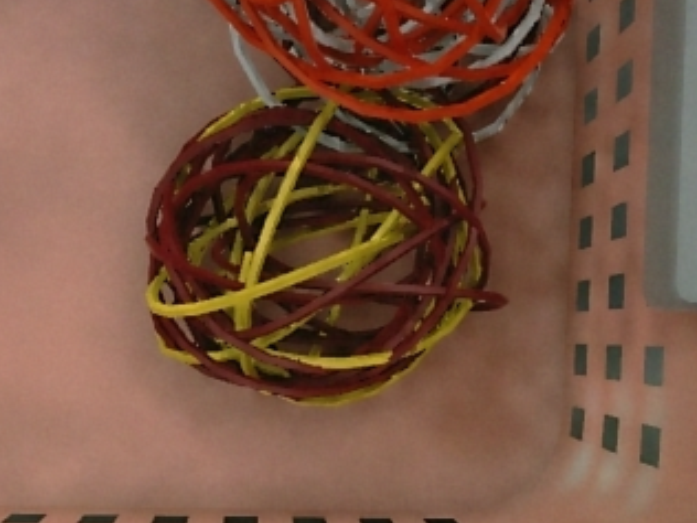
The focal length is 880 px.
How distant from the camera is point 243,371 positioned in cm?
19.1

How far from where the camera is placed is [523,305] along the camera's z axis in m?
0.218

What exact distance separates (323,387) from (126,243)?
64mm

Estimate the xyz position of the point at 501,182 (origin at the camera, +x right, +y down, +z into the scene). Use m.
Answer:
(0.039, -0.020, 0.221)

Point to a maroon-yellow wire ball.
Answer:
(420, 329)

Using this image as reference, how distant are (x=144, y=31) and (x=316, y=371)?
3.77 inches

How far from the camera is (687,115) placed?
0.141 m

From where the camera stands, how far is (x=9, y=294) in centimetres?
21.4

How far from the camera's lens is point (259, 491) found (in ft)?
0.693

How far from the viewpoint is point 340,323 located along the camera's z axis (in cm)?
21.6

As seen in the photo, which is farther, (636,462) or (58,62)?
(58,62)

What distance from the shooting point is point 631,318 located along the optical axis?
0.179 m

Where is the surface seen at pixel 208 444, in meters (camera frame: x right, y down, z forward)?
(-0.033, 0.044, 0.212)

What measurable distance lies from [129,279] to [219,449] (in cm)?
4.5

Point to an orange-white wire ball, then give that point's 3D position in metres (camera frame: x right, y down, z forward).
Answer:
(442, 23), at (0.018, -0.044, 0.164)

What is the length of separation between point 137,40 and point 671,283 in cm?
14.1

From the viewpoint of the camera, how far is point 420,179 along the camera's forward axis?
0.581ft
